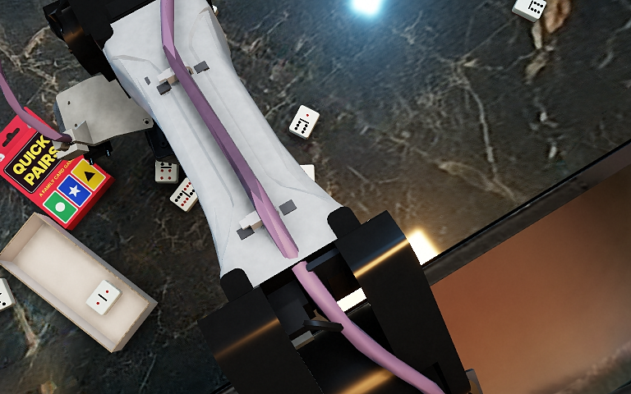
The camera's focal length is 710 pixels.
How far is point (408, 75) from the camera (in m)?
0.76
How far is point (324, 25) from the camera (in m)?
0.76
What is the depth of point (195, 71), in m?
0.35
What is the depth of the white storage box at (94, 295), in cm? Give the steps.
Real size: about 15.1 cm
Edges: (15, 233), (137, 329)
Size in pixels = sqrt((137 - 15)^2 + (329 - 233)^2) = 155 px
Distance from the camera = focal length * real size / size in pixels = 710 * 15.1 / 155 = 69.2 cm
